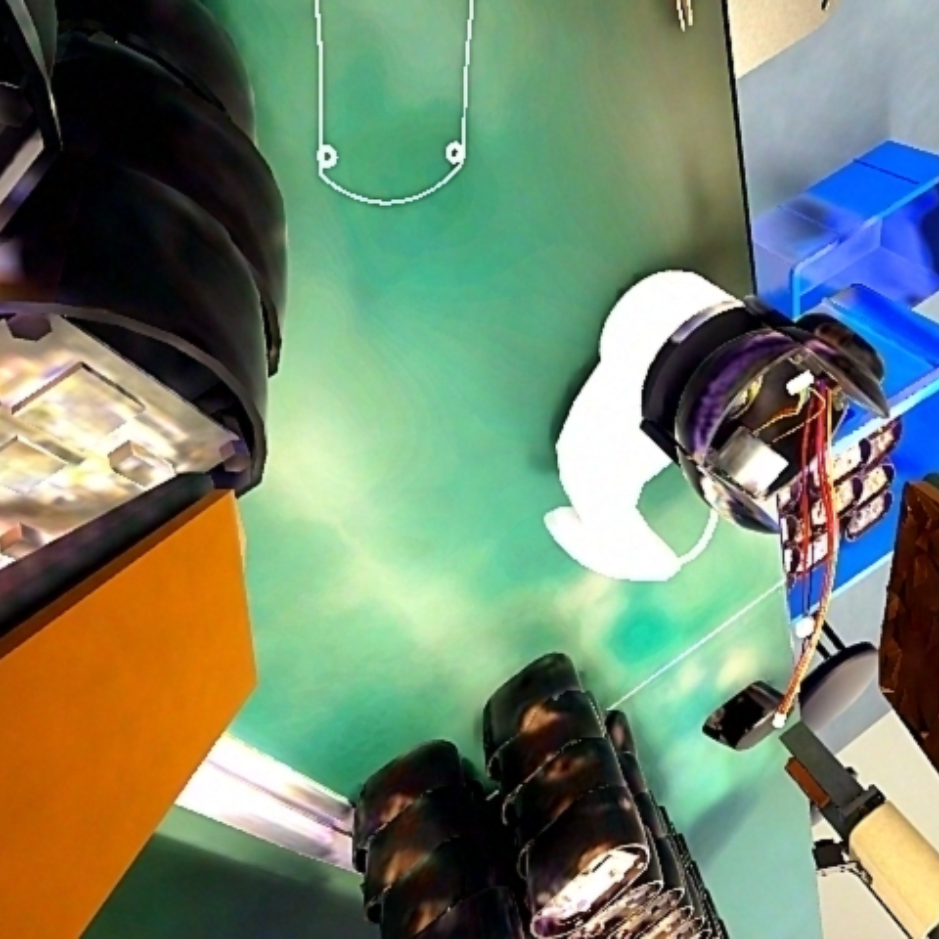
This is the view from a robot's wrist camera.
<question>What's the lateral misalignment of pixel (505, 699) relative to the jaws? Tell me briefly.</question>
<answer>Close to 4.1cm to the left.</answer>
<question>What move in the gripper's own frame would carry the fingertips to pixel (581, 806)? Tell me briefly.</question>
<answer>It needs 0.8cm to the right, 27.6cm down and 29.7cm forward.</answer>
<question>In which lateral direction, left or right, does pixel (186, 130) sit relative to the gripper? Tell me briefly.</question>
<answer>Pretty sure it's left.</answer>
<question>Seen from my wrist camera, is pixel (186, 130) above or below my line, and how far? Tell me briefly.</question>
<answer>About 5.9cm up.</answer>
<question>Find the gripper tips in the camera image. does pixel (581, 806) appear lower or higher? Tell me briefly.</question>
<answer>Pixel (581, 806) is lower in the camera image.</answer>
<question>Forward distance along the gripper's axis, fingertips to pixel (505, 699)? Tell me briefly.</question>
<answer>I'd say 36.8cm.</answer>
